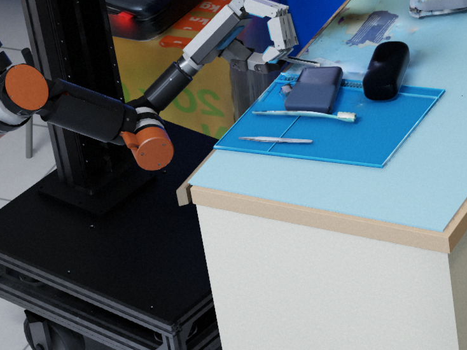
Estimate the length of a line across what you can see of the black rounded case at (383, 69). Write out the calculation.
Physical span ~ 6.4 cm
Edges: (368, 64), (403, 77)
Apparent span = sqrt((403 - 368)**2 + (77 - 64)**2) = 37 px
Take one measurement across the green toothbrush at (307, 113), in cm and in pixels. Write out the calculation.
Physical span ~ 15.3 cm
Edges: (271, 110), (356, 117)
Apparent span = sqrt((356 - 271)**2 + (117 - 110)**2) = 85 px
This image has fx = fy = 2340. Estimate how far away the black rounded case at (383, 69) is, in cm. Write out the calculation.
Depth = focal length * physical span / apparent span = 2340 * 6.4 / 37 = 404.8 cm
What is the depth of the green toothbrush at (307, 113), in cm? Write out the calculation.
Depth = focal length * physical span / apparent span = 2340 * 15.3 / 85 = 421.2 cm
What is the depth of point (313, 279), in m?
3.822
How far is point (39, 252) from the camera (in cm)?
460.0
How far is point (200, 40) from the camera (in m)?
4.045
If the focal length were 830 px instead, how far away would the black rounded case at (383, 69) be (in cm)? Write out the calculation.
Depth = focal length * physical span / apparent span = 830 * 6.4 / 37 = 143.6 cm
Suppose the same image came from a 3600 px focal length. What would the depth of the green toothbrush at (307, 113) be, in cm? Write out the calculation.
Depth = focal length * physical span / apparent span = 3600 * 15.3 / 85 = 648.0 cm
